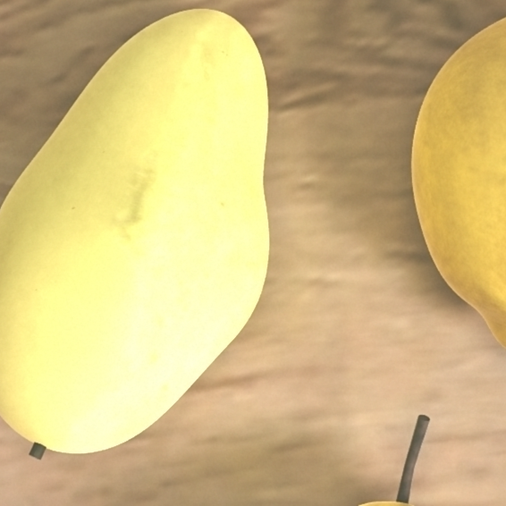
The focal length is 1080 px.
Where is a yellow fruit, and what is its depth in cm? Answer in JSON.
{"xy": [126, 310], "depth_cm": 22.3}
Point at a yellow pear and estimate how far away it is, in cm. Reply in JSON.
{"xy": [413, 457], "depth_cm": 24.5}
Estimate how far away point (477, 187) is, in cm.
22.5
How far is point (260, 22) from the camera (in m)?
0.290
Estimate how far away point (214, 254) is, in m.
0.228
